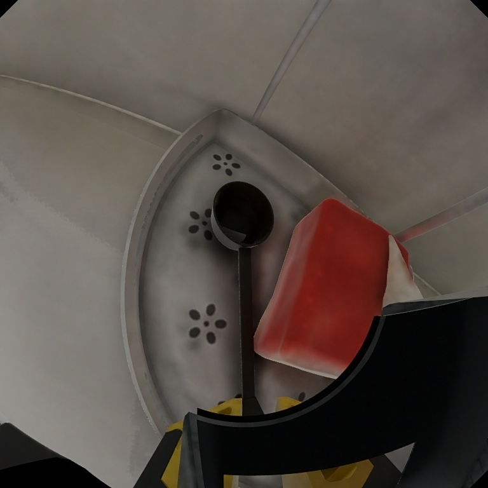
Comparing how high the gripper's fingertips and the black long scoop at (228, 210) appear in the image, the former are lower.
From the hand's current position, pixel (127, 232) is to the left.
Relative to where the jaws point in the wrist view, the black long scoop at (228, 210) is 7.6 cm up.
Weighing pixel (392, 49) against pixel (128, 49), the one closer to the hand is pixel (392, 49).
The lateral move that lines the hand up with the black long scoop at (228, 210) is 1.9 cm to the left.
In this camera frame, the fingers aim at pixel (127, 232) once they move up.
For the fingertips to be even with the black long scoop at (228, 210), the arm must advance 9.9 cm.
